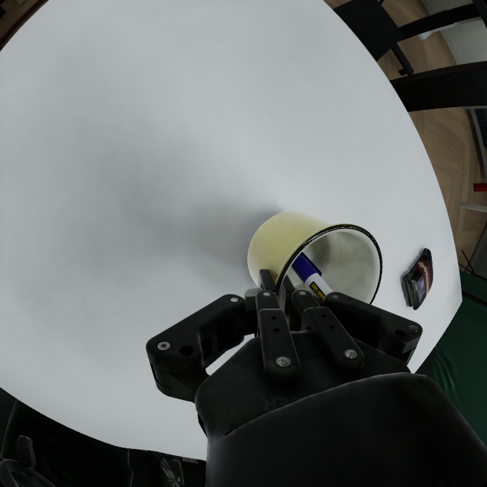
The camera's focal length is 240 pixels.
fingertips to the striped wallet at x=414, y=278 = 0.334 m
